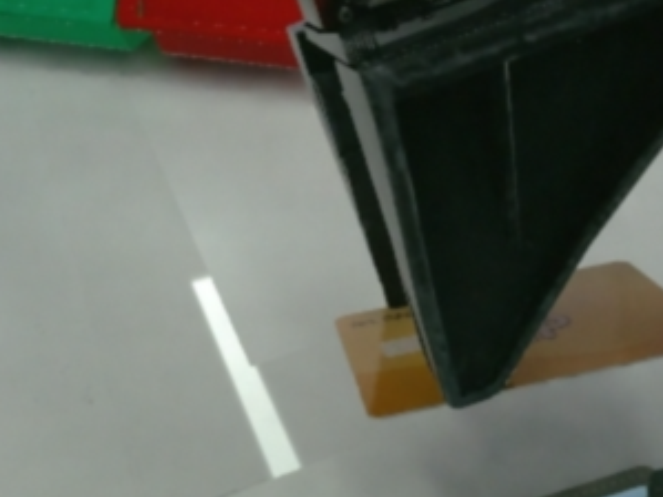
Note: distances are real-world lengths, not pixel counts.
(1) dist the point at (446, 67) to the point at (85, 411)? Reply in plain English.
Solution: Straight line: 20.8 cm.
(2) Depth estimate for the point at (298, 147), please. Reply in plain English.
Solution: Looks like 41.3 cm.
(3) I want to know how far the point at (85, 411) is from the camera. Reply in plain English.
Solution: The point at (85, 411) sits about 29.4 cm away.
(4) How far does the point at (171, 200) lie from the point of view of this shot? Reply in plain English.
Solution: The point at (171, 200) sits about 38.7 cm away.
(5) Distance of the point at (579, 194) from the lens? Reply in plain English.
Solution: Maybe 16.7 cm.
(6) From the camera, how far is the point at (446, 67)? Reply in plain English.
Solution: 13.3 cm, roughly.
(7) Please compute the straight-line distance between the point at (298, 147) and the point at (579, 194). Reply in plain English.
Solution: It's about 25.7 cm.
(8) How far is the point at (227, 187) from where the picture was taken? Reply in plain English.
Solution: Close to 39.2 cm.
